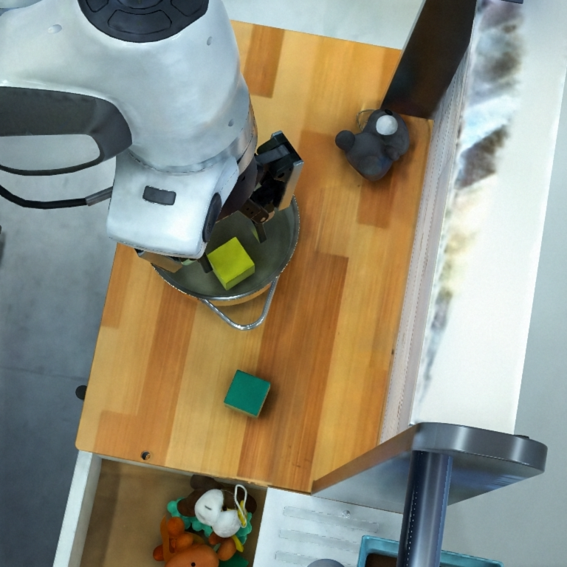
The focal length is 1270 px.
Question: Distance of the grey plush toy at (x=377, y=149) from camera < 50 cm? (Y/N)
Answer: N

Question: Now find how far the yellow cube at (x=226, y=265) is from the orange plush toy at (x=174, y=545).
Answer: Around 24.4 cm.

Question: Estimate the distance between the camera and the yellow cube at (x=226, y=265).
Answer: 104.3 cm from the camera.

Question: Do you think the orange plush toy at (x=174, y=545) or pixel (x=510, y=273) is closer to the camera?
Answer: Pixel (x=510, y=273), it seems.

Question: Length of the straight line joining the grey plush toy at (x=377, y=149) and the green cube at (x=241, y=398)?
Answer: Best guess: 23.9 cm.

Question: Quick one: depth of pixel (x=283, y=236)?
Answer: Depth: 107.8 cm.

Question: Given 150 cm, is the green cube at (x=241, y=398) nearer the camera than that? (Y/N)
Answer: Y

